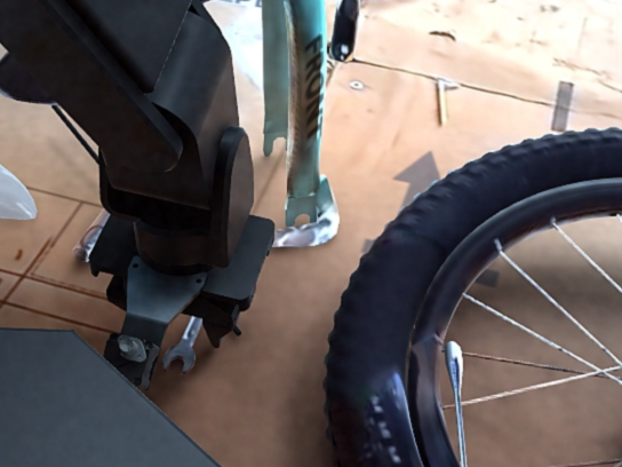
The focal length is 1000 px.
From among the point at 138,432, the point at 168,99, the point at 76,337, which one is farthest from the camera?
the point at 168,99

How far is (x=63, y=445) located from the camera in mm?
325

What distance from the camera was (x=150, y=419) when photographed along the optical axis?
0.335m

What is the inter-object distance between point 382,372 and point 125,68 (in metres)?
0.254

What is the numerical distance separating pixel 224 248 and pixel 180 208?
0.034 meters

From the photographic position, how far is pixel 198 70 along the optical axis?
486mm

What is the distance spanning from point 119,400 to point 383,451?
0.260 meters

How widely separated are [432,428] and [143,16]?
0.293 metres

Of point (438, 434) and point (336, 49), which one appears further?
point (336, 49)

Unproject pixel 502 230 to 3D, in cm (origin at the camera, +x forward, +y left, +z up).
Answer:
(68.0, -13.0, 0.2)

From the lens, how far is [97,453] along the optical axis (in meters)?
0.324

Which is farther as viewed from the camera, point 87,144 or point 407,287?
point 87,144

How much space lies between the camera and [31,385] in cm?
34.2

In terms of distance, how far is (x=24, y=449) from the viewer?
323 mm

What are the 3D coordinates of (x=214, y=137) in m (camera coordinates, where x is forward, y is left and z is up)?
(0.518, 0.050, 0.050)

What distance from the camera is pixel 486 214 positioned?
688 mm

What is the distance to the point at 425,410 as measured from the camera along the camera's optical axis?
23.42 inches
